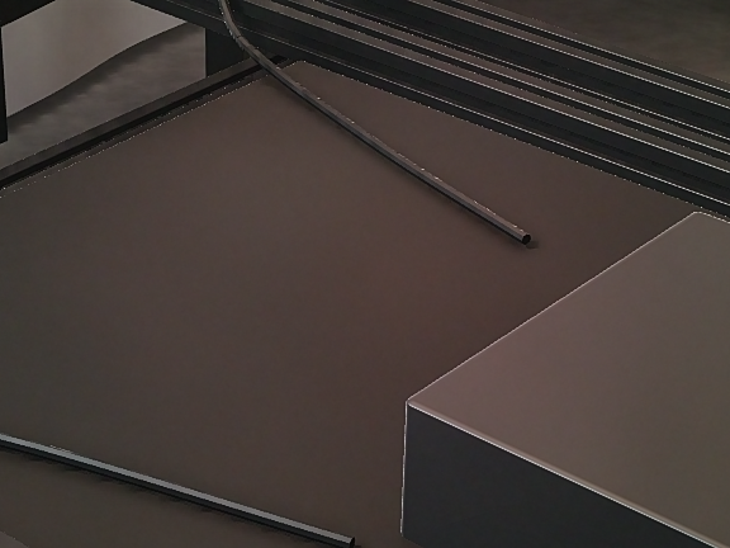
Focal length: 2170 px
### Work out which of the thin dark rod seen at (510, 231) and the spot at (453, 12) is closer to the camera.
The thin dark rod seen at (510, 231)

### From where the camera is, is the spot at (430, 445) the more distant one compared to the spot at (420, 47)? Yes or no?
No

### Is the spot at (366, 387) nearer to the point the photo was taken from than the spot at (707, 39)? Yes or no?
Yes

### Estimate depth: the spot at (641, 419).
0.89 m

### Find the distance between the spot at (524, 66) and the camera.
1.36 m

